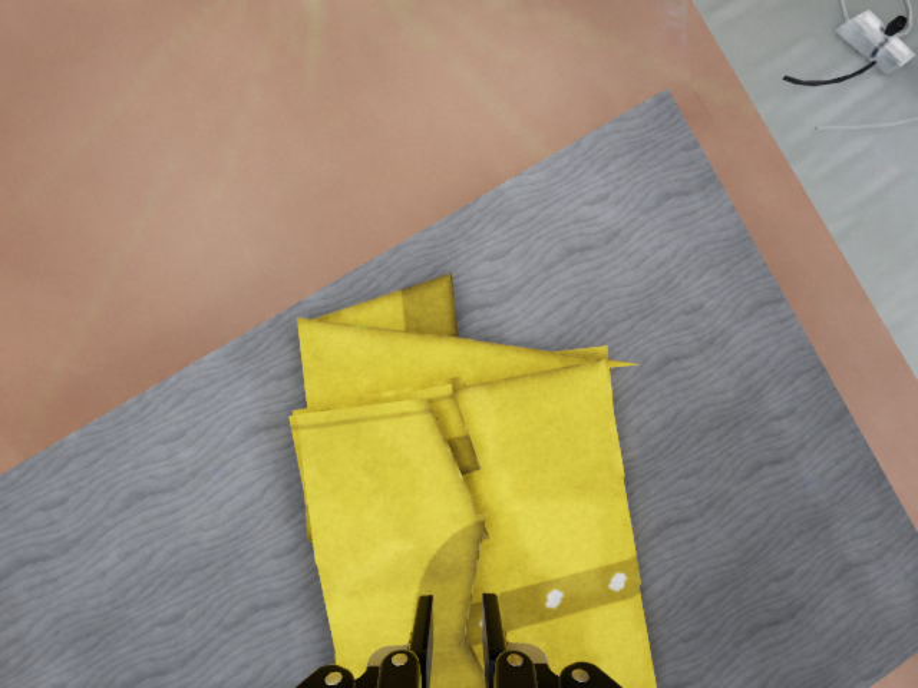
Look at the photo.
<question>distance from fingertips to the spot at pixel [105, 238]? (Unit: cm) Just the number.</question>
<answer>33.7</answer>
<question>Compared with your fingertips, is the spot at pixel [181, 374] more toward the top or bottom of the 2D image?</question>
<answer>top</answer>
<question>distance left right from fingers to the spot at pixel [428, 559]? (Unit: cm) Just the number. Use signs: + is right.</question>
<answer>-1.4</answer>
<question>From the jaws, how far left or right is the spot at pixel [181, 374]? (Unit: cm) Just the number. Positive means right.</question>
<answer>-14.1</answer>
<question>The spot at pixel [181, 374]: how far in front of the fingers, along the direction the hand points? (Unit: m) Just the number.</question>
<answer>0.036</answer>
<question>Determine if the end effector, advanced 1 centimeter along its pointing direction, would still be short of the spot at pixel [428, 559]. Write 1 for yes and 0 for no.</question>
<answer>1</answer>
